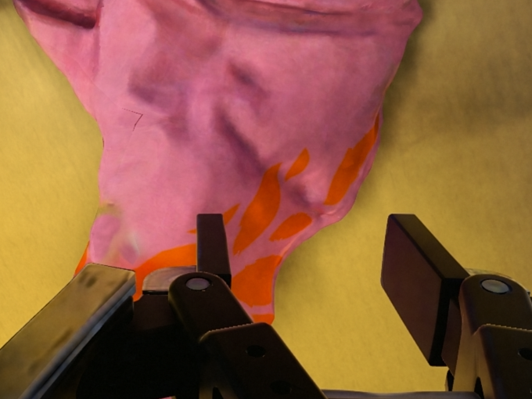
how far ahead along the gripper direction is the point at column 110, row 206
Give it in meters. Tell me briefly.

About 0.05 metres.

Give the fingertip-relative position of the point at column 145, row 83, gripper frame. Give it in meters. Tell me briefly.

Looks like 0.05 metres left, 0.03 metres up and 0.05 metres forward.

Can you confirm the jaws are lined up with the point at column 110, row 206 to within 0.025 metres? (yes/no)

No.

